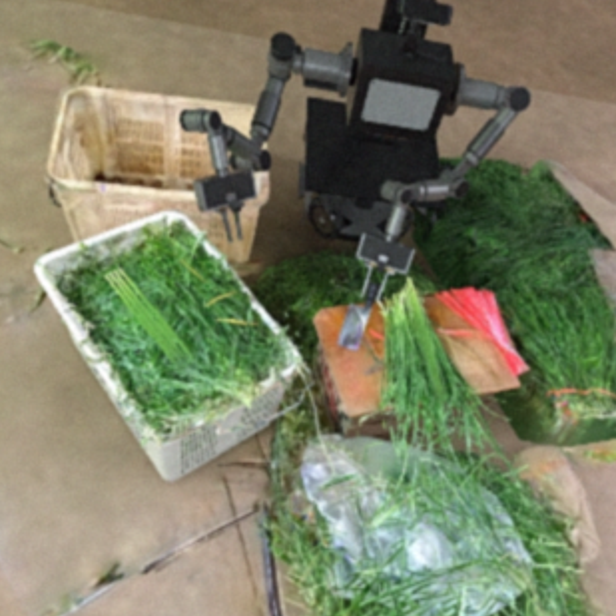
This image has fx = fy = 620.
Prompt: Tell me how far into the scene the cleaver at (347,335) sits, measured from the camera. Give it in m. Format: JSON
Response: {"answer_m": 1.85}

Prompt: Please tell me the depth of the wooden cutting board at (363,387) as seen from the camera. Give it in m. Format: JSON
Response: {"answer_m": 1.75}

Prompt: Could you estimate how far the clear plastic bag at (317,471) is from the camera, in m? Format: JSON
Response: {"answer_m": 1.78}

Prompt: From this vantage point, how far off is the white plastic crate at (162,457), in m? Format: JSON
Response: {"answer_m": 1.64}

